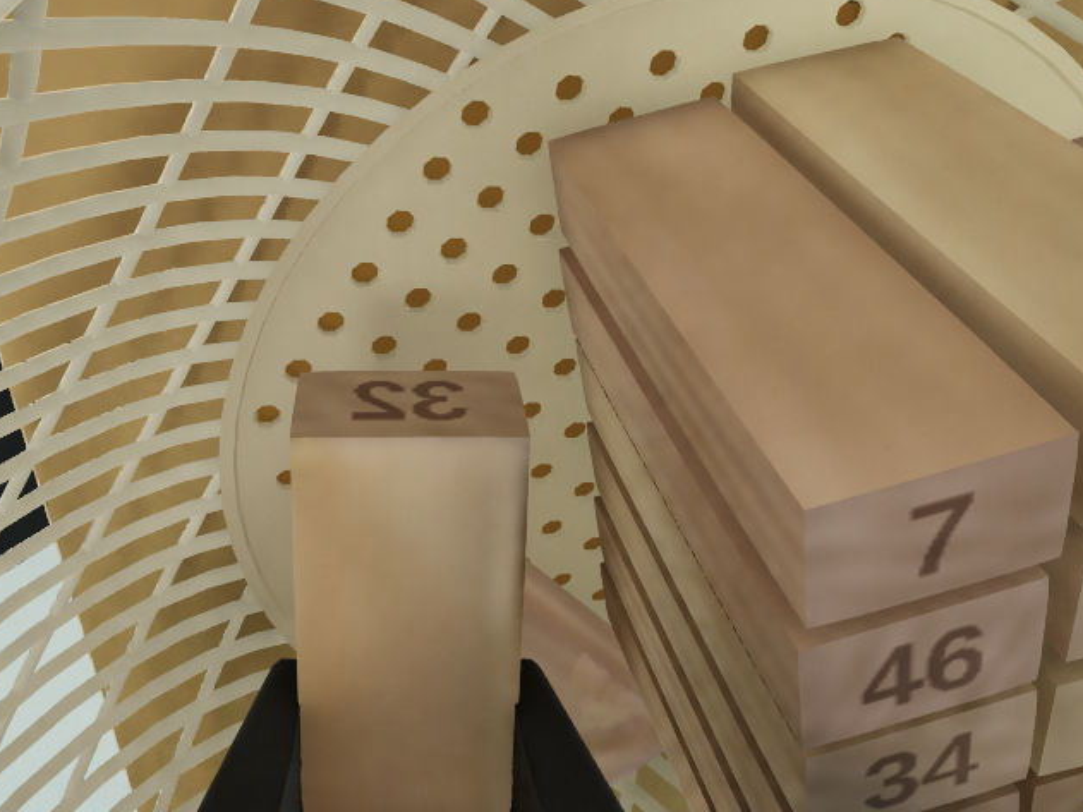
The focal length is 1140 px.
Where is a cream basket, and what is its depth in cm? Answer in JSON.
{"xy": [459, 249], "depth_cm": 15.0}
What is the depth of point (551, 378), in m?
0.159
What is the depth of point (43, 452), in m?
0.124
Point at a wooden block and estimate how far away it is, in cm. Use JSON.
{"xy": [786, 366], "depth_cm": 9.6}
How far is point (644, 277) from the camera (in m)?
0.111
